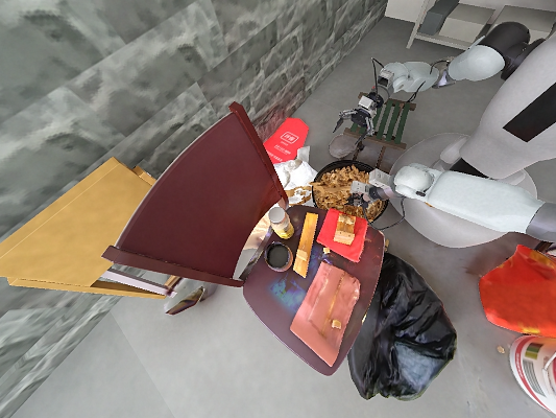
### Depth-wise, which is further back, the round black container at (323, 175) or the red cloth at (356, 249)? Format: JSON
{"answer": "round black container"}

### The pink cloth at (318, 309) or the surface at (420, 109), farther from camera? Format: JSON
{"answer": "surface at (420, 109)"}

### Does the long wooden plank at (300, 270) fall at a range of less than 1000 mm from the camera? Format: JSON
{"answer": true}

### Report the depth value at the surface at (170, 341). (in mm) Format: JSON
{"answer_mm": 1124}

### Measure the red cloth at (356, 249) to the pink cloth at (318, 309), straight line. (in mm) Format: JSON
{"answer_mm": 238}

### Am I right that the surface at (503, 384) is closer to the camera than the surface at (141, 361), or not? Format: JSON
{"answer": true}

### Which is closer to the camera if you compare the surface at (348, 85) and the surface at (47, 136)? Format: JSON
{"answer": "surface at (47, 136)"}

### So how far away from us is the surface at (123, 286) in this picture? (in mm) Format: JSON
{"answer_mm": 991}

